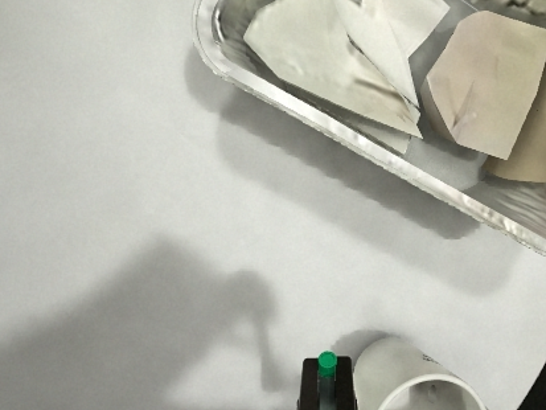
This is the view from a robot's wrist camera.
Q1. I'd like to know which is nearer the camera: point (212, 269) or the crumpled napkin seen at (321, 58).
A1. the crumpled napkin seen at (321, 58)

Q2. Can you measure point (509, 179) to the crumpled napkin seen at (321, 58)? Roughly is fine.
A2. approx. 20cm

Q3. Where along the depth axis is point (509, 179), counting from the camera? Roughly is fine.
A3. approx. 25cm

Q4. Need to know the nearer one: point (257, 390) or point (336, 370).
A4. point (336, 370)

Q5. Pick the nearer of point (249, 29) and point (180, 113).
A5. point (249, 29)

